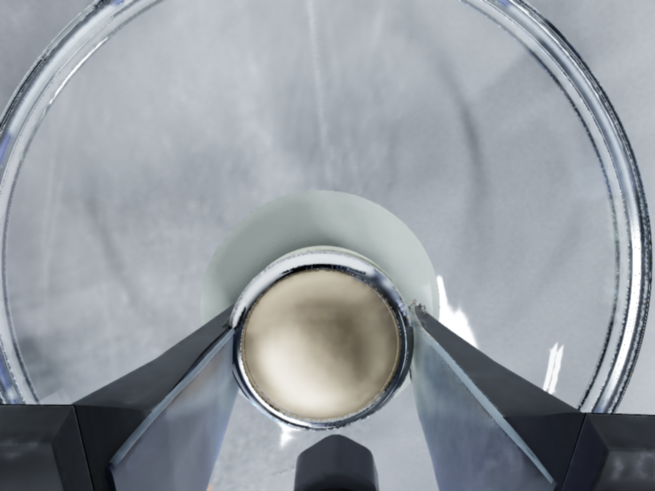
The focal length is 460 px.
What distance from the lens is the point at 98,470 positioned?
2.37 inches

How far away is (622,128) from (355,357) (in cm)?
12.4

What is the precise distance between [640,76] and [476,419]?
20.5cm

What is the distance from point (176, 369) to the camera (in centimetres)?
8.9

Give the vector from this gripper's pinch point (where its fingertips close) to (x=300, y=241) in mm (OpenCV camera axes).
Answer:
(-7, -23, 1)

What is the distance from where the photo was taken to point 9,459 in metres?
0.050

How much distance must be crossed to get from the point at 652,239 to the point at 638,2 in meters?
0.108

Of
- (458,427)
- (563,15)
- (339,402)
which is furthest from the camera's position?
(563,15)

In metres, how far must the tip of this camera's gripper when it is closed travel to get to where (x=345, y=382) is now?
0.026

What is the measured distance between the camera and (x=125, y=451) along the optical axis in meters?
0.065

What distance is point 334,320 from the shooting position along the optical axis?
0.349 feet

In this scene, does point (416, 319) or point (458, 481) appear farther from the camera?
point (416, 319)

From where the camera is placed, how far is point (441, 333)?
0.109 meters

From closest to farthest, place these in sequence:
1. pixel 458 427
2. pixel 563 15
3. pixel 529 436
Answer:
pixel 529 436 < pixel 458 427 < pixel 563 15

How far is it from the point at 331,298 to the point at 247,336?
22 millimetres

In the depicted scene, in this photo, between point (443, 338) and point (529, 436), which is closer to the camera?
point (529, 436)

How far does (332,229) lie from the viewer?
133 millimetres

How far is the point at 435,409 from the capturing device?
102 millimetres

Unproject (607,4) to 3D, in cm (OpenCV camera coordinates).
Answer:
(12.5, -10.7, 20.6)

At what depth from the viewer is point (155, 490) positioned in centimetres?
7.6

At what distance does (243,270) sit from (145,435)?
0.217 ft

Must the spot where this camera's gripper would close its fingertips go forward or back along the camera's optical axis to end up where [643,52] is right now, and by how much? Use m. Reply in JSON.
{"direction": "forward", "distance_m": 0.077}

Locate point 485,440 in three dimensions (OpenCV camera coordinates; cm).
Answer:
(2.7, 3.3, 7.8)

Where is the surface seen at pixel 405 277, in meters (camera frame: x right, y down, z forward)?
(0.023, 0.009, 0.136)

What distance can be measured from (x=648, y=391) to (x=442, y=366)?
202 mm

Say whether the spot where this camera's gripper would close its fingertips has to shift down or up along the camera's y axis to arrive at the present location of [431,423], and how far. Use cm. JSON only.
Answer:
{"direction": "down", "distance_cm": 1.9}
